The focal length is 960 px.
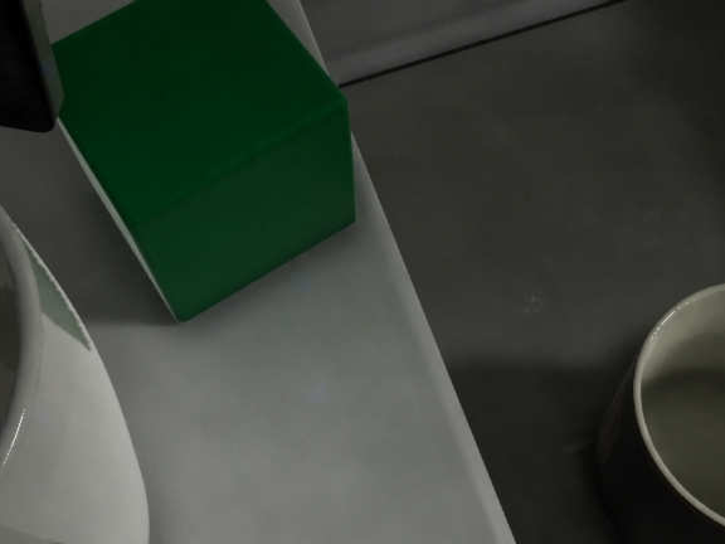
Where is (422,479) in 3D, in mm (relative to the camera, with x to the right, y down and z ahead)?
(13, 44, 203)

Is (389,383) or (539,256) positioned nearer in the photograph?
(389,383)

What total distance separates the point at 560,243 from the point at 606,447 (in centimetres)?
11.3

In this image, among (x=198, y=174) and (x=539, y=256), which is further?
(x=539, y=256)

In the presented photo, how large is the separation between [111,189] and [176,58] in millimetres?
32

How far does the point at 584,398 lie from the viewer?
1.363 ft

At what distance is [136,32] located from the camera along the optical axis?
0.645 feet

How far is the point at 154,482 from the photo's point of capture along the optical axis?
0.205 m

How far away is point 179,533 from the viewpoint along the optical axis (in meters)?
0.200

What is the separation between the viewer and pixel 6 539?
10.8 cm

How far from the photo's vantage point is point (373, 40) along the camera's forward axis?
19.19 inches

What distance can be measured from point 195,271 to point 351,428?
4.8cm

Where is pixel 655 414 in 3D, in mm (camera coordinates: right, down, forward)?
(120, 58, 398)

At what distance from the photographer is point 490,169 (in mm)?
468

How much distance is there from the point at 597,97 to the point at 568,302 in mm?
115

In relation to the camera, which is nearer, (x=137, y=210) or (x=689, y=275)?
(x=137, y=210)

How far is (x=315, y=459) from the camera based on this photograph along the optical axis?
0.206 metres
